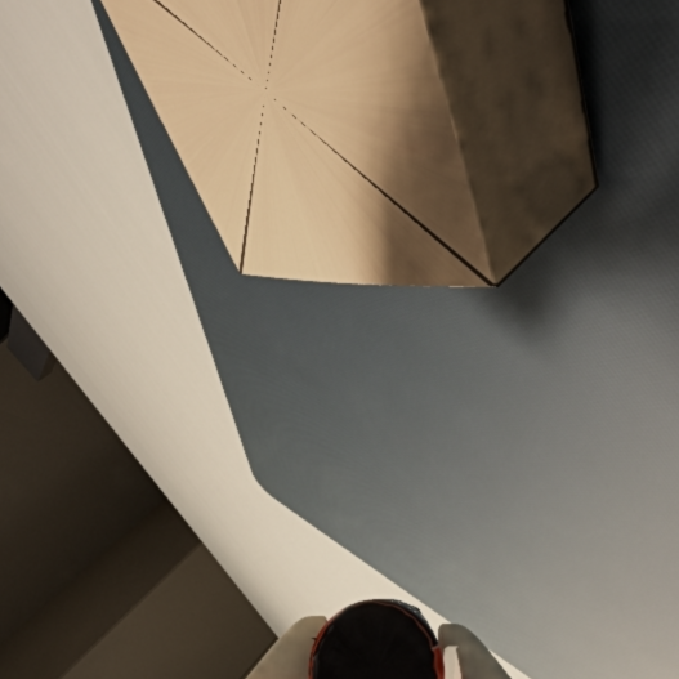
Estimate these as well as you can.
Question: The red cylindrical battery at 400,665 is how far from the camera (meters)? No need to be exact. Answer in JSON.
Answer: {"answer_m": 0.09}

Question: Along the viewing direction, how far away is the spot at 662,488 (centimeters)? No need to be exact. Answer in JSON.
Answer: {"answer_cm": 14}

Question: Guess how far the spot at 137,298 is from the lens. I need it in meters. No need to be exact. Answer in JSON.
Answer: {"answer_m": 0.29}

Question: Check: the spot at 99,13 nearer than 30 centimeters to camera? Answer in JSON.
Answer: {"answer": true}

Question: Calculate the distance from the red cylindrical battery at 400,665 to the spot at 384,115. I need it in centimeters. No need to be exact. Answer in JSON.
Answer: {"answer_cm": 7}

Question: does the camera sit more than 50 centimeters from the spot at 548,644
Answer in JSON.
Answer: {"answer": false}

